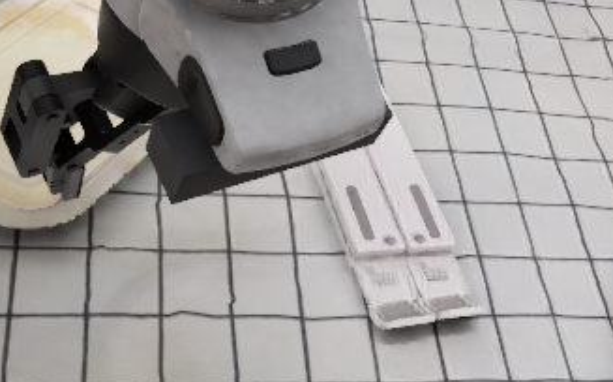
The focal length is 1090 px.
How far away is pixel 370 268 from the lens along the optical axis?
25.31 inches

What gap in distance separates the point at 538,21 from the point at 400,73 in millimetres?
150

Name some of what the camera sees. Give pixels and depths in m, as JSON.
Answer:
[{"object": "white folded laptop stand", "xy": [409, 249], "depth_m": 0.650}]

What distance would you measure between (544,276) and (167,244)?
22.9cm

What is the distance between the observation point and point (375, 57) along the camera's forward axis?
2.640ft

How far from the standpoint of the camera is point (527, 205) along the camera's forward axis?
712mm

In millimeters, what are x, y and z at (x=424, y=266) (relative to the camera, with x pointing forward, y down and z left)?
(650, 45, -70)

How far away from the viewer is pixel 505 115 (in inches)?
30.57

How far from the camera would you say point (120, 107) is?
49.0cm

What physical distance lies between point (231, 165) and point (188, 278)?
245 millimetres

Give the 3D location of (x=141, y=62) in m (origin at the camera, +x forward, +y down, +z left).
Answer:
(0.445, -0.050, 0.063)

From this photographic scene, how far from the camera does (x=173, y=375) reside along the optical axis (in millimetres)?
582

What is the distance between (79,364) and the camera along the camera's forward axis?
1.906 ft

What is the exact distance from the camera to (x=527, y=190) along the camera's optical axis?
72.2 centimetres
